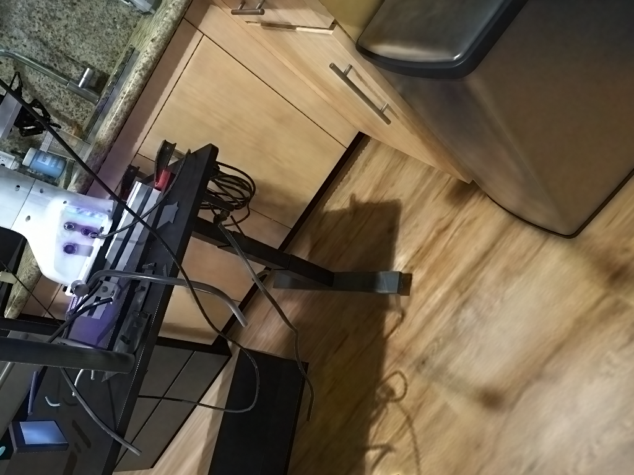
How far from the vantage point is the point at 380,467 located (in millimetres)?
981

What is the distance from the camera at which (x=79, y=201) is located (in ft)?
2.369

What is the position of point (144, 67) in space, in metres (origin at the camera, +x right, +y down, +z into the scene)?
(-0.463, -0.456, 0.947)

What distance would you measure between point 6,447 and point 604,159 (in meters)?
2.060

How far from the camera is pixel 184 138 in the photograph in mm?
1112

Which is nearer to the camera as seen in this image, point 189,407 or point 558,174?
point 558,174

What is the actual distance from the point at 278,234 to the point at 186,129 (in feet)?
1.792

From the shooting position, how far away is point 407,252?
1.168 meters

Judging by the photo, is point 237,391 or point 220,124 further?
point 237,391

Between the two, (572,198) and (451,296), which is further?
(451,296)

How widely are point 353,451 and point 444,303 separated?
519 millimetres

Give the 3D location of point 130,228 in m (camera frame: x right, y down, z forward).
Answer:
(-0.394, -0.019, 0.748)

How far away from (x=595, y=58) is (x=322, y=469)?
122.0 cm

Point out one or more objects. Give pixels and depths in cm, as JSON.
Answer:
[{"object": "cord", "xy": [101, 422], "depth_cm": 53.0}, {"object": "tap spout", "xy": [48, 72], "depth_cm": 127.7}, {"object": "blue container", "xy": [54, 166], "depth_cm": 135.4}]

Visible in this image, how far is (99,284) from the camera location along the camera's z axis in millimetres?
610

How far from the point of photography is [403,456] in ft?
3.111

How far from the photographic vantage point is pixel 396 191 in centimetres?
129.2

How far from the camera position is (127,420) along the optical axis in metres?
0.545
